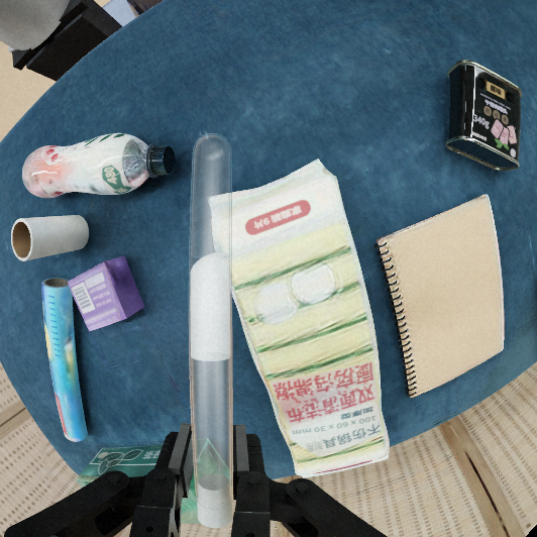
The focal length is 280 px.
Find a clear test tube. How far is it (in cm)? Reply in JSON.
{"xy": [214, 432], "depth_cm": 11.0}
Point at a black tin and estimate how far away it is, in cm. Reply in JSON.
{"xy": [487, 134], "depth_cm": 18.6}
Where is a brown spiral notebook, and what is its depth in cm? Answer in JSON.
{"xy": [432, 283], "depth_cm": 24.9}
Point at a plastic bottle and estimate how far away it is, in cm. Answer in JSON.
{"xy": [61, 174], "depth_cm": 27.2}
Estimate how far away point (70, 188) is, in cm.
28.6
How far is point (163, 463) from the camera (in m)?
0.097
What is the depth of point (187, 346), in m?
0.329
